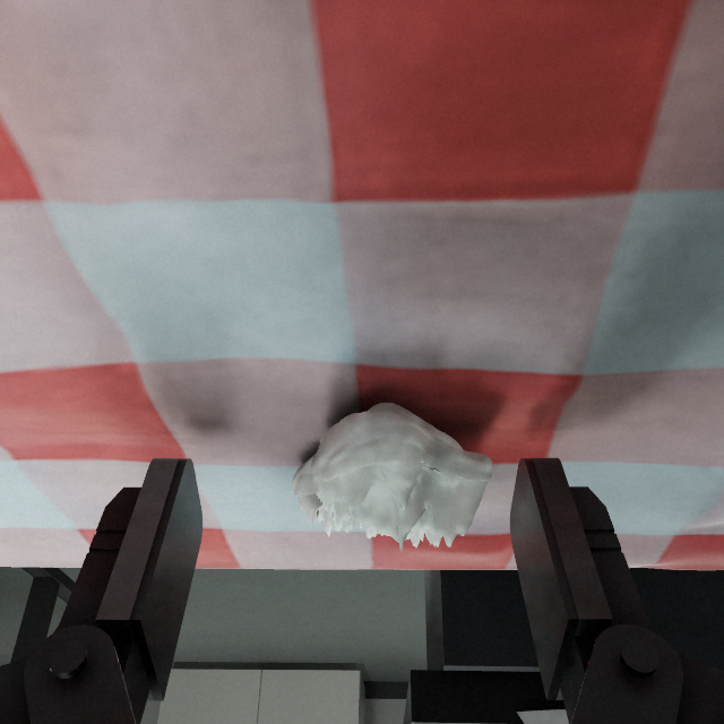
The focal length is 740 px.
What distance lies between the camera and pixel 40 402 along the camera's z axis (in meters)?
0.140

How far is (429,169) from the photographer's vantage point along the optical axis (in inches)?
3.86

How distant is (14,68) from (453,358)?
0.262 ft

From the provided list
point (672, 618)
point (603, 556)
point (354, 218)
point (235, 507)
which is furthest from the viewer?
point (672, 618)

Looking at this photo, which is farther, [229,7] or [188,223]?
[188,223]

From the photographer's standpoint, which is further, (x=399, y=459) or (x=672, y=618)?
(x=672, y=618)

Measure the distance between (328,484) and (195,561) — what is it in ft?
0.115

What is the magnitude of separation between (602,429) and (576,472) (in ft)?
0.065

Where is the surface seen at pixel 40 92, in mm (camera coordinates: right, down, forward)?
(-39, -32, 88)

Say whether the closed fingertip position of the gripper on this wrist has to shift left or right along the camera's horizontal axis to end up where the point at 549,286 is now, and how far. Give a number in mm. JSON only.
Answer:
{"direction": "right", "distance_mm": 30}

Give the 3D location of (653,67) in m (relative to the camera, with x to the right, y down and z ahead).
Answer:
(0.034, -0.034, 0.085)

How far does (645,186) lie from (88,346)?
3.81 inches

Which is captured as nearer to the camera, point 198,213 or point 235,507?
point 198,213

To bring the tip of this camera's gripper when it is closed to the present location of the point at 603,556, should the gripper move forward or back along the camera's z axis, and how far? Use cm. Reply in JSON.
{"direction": "back", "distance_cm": 2.1}

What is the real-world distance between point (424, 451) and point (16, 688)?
71 mm

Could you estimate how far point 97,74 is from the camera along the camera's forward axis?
86 mm

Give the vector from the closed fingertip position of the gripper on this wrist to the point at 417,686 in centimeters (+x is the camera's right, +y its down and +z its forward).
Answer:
(2.7, 12.4, 19.7)

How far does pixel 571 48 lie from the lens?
3.24 inches

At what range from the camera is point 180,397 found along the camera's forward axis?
0.144 metres

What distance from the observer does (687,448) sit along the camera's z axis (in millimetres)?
157

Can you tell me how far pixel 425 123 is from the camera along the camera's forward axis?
0.301ft

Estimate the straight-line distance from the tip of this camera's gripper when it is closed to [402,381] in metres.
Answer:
0.025

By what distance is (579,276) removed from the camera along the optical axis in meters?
0.112

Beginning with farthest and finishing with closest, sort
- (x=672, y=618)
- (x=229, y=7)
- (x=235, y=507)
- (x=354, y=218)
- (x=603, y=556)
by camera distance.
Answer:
(x=672, y=618)
(x=235, y=507)
(x=603, y=556)
(x=354, y=218)
(x=229, y=7)

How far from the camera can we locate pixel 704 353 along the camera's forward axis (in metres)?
0.127

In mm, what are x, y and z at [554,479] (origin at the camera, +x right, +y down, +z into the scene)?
(35, 21, 132)
